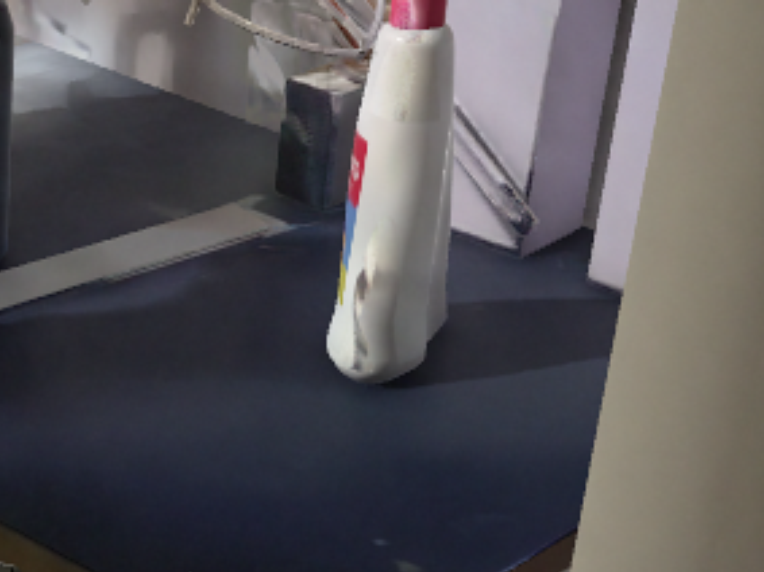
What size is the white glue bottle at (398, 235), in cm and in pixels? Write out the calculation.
Real size ~ 15.1 cm
Edges: (379, 382), (427, 29)
Size in the image = sqrt((427 - 379)**2 + (382 - 29)**2) = 356 px
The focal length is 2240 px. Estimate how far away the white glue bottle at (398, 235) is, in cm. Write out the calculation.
Depth = focal length * real size / size in the image = 2240 * 15.1 / 356 = 95.0 cm
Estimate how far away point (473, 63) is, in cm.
108.4
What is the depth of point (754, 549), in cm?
42.3
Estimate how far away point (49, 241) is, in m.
1.088
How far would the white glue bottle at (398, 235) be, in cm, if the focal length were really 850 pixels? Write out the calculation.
Depth = focal length * real size / size in the image = 850 * 15.1 / 356 = 36.1 cm
